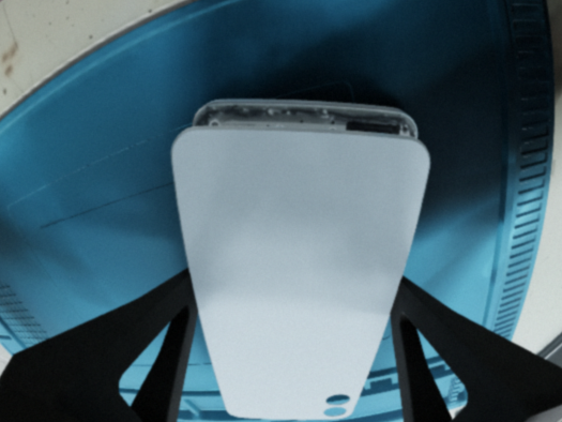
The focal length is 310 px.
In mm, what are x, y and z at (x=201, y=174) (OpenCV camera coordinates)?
(-23, -11, 88)

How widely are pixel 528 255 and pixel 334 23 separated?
0.491 ft

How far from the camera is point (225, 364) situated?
0.131 m

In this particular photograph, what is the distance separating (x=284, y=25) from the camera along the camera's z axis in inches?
3.54

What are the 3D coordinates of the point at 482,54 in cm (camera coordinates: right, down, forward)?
(7.2, -5.8, 8.7)

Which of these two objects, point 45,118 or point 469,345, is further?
point 45,118

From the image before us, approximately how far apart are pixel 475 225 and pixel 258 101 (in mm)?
107

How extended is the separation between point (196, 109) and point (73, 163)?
0.214 feet

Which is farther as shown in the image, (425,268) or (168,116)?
(425,268)

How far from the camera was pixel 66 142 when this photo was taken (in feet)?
0.371

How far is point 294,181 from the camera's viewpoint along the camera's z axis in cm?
8.8

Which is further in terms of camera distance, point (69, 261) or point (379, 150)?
point (69, 261)

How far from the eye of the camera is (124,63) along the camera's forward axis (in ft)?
0.319

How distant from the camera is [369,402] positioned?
202 mm

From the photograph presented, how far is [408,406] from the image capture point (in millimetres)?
84

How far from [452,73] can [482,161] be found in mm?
39

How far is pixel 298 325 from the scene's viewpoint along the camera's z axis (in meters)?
0.116
